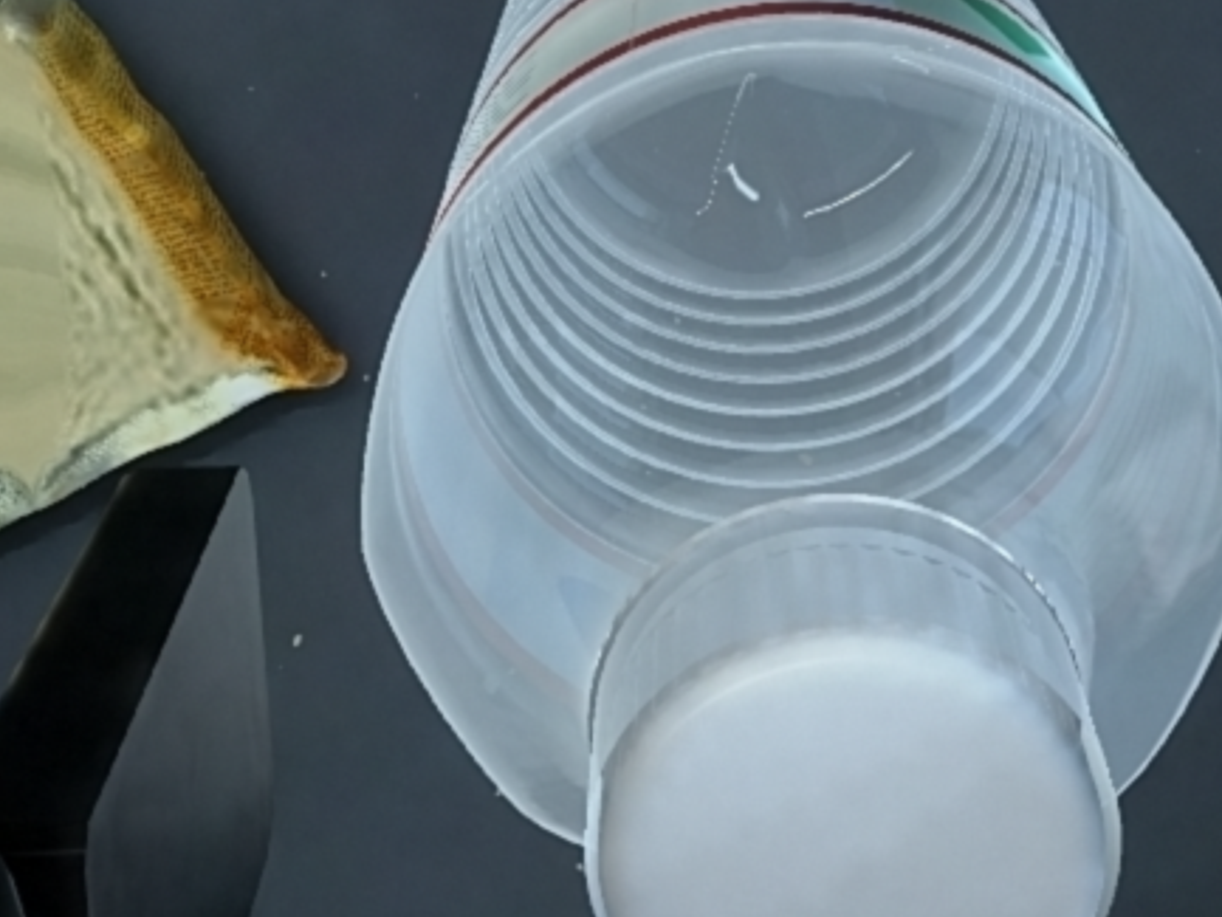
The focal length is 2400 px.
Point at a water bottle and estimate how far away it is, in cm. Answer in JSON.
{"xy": [706, 252], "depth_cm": 14.2}
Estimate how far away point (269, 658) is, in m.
0.33
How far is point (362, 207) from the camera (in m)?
0.31
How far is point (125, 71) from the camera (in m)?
0.30
